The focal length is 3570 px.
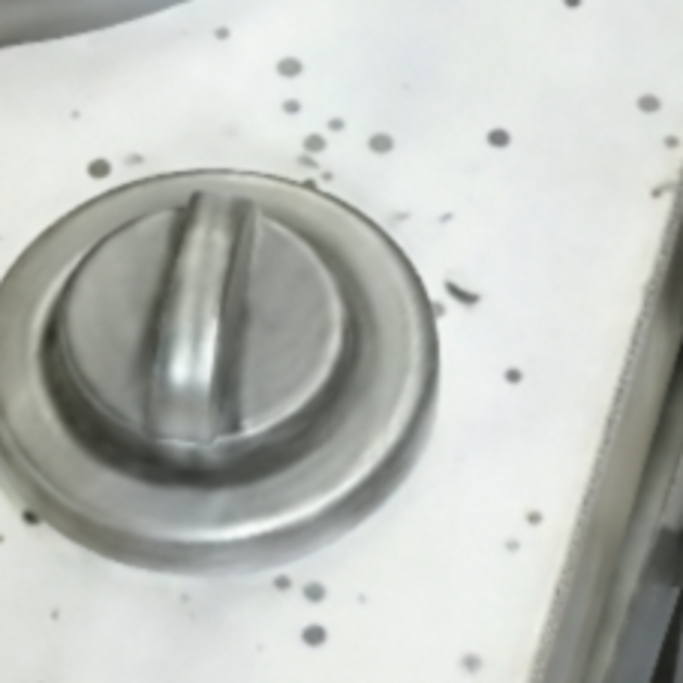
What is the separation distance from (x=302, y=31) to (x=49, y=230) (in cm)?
4.5

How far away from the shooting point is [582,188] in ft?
1.41

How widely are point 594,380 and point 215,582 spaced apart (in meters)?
0.05

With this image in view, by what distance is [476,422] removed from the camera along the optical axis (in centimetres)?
41.1

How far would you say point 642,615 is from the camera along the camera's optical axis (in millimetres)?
530

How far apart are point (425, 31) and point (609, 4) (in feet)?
0.08

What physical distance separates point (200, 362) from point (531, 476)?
0.04m

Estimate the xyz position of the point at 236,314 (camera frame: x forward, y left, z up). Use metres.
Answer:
(0.402, 0.012, 0.003)

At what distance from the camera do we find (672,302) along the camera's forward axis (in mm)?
499

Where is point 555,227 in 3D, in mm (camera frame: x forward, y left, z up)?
(426, -25, 14)

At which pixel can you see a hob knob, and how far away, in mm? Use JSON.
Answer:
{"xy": [142, 350], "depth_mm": 402}

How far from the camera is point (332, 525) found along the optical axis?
0.40 meters

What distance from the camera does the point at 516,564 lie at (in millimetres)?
401

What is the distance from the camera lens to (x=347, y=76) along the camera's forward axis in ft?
1.44

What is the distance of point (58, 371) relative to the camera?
409 mm
